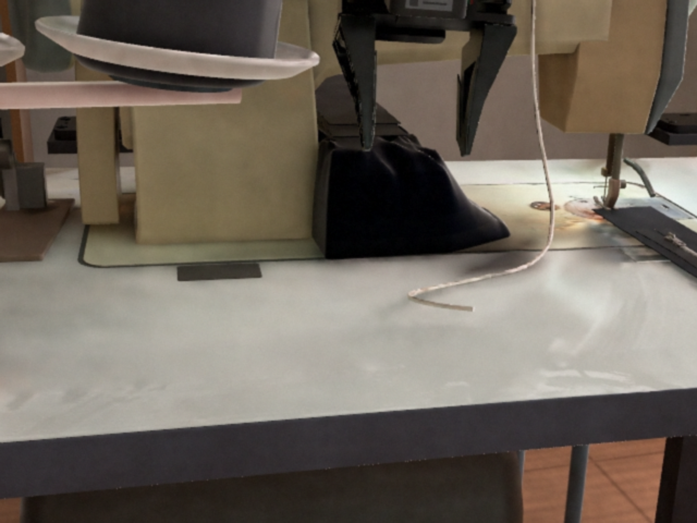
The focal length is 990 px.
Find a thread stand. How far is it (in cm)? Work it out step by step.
Position in the image: (90, 46)
Opposite edges: (43, 34), (310, 67)
Apparent size = sqrt((310 - 43)^2 + (67 - 34)^2) = 269 px
Physical size: about 11.7 cm
Distance from the camera = focal length * physical size / apparent size = 990 * 11.7 / 269 = 43.1 cm
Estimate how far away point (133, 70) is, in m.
0.434
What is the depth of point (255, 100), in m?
0.708
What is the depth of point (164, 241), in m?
0.725
